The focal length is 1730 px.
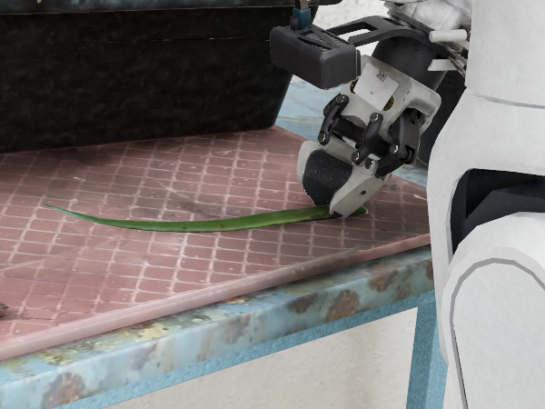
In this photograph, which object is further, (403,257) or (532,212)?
(403,257)

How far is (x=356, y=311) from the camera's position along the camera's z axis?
4.125 feet

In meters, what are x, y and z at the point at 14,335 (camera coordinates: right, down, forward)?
(-0.162, 0.083, 1.089)

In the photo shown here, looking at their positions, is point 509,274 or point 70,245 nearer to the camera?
point 509,274

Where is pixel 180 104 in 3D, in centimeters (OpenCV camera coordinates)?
(-7.7, -8.3, 143.8)

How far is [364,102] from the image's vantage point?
132.2cm

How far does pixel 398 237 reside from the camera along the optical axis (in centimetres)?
131.0

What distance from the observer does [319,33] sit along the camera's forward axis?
1250 mm

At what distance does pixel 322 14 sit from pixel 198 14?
528 millimetres

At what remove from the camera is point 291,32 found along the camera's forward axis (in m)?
1.252

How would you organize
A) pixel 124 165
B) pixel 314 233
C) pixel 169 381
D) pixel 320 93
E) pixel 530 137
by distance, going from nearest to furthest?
pixel 530 137 < pixel 169 381 < pixel 314 233 < pixel 124 165 < pixel 320 93

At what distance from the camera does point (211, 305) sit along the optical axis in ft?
3.889

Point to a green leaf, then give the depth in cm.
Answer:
(325, 214), 133.1 cm

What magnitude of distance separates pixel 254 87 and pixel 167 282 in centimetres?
34.0

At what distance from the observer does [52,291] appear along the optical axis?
116.0cm

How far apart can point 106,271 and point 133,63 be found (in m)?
0.240

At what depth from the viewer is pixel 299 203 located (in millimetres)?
1364
